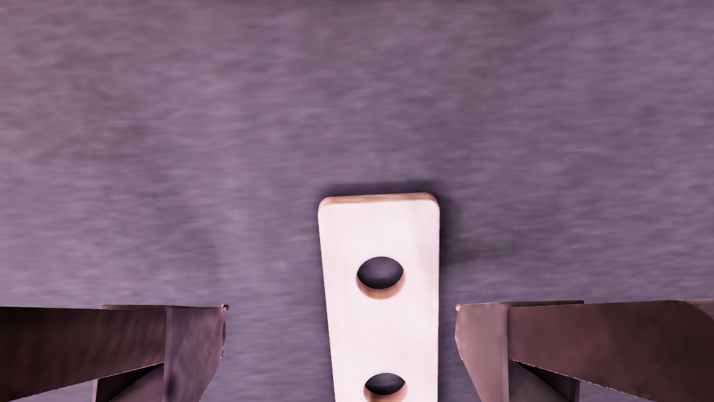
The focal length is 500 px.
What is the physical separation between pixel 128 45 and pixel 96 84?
1.2cm

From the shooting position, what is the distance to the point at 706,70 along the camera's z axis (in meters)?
0.11

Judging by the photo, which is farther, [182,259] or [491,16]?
[182,259]

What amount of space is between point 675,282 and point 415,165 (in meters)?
0.08

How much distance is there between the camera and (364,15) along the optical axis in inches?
4.27

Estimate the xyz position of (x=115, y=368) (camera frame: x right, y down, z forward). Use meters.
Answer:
(-0.035, 0.025, 0.074)

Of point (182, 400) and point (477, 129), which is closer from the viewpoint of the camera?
point (182, 400)

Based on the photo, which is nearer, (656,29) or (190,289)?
(656,29)

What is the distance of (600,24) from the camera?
0.11m

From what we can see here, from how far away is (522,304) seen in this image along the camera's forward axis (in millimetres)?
88

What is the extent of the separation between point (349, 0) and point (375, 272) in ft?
0.22

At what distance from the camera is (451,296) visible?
136 mm

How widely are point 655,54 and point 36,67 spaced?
137 millimetres

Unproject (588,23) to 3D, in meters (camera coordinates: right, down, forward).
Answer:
(0.051, -0.039, 0.110)

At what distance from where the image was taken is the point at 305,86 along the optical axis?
114mm

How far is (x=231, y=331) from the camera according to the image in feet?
0.46

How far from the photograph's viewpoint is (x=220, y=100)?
4.53 inches
